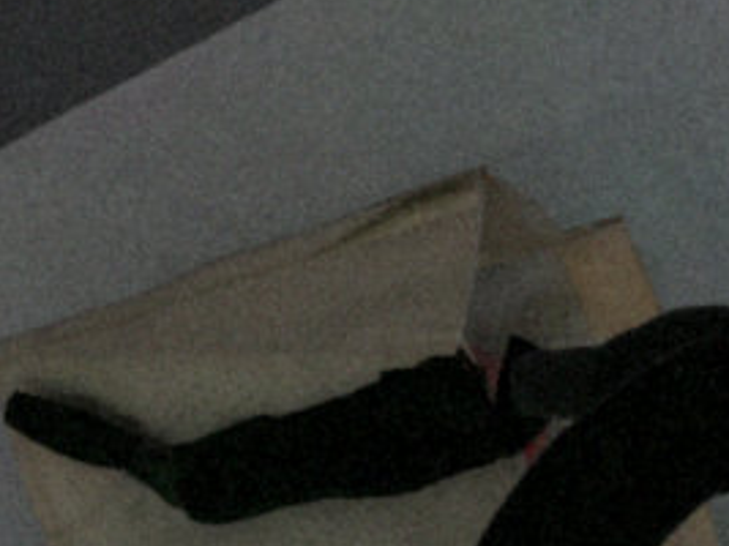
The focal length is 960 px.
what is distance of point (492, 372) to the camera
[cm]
Estimated at 36.5 cm.

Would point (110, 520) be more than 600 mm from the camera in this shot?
No.

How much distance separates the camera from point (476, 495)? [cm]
26.3 cm.

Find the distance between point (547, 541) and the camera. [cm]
9.3 cm, roughly.

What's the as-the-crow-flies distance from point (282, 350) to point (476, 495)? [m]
The distance is about 0.070 m.

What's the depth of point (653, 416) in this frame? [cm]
The depth is 8.9 cm.

